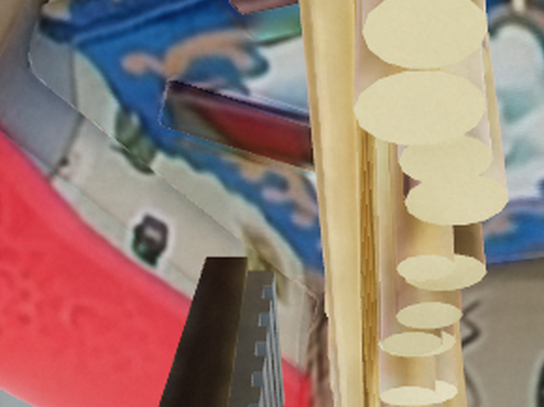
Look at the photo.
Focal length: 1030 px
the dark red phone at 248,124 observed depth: 90 cm
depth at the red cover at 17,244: 98 cm
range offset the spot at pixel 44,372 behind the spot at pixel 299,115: 21 cm
